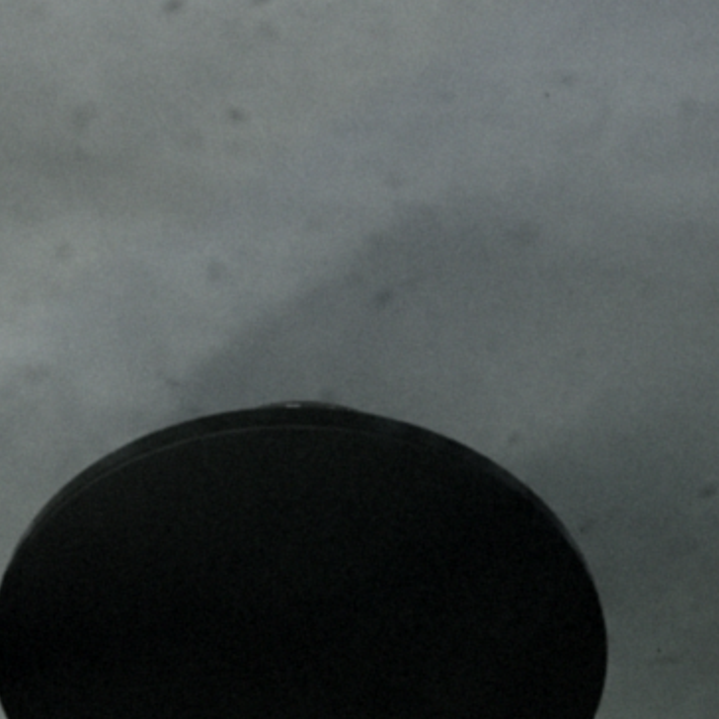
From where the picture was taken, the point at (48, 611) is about 12.4 centimetres away.
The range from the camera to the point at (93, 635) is 12.5 centimetres.
